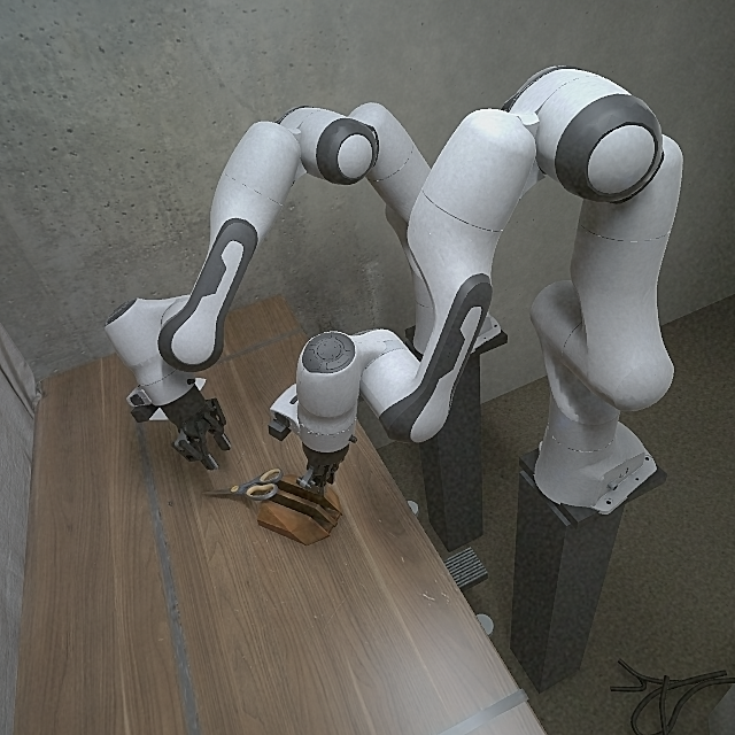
How far is the spot at (226, 337) from where the picture was taken?
1.59m.
What's the distance to the grey scissors located at (262, 485) from the camera position?
1.11m.
In terms of depth, which comes first from the camera: the spot at (412, 424) or the spot at (585, 1)?
The spot at (412, 424).
From the camera, how far is the spot at (94, 330)?
1.55m.
